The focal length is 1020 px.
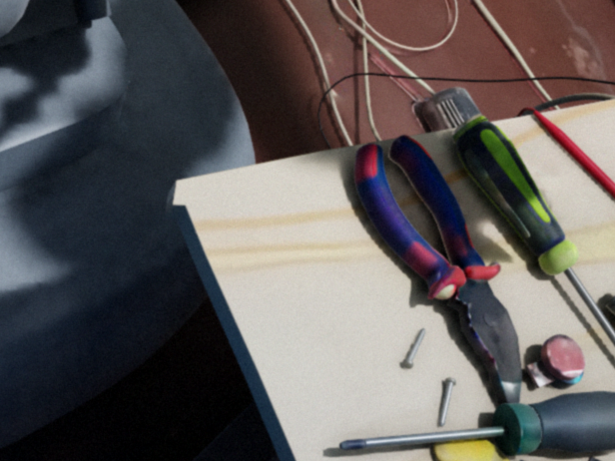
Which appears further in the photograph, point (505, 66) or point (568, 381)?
point (505, 66)

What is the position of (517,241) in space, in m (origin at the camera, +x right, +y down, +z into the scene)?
(0.147, 0.008, 0.715)

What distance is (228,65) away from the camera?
1.362m

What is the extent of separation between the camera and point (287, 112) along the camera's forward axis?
4.476ft

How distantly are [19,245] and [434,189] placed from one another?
351 mm

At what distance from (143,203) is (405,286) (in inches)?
12.67

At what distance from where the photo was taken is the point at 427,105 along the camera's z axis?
1435mm

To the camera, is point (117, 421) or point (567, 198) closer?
point (567, 198)

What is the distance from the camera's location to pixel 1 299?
803 millimetres

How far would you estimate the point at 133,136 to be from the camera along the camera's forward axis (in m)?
0.921

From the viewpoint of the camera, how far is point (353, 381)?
0.606 m

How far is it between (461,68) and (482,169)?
2.880 feet

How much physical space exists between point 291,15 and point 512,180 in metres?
0.822

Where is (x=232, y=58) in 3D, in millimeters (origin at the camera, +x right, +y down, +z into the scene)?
(-101, -232, 1371)

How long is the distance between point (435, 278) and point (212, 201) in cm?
14.8

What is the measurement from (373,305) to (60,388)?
13.50 inches

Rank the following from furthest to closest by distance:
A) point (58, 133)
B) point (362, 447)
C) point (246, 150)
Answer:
1. point (246, 150)
2. point (58, 133)
3. point (362, 447)

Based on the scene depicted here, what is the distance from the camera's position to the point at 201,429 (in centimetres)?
110.0

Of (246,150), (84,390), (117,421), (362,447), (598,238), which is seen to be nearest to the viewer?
(362,447)

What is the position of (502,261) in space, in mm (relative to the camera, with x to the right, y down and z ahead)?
(134, 21, 700)

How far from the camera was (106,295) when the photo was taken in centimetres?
84.7

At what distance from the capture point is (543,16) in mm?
1696
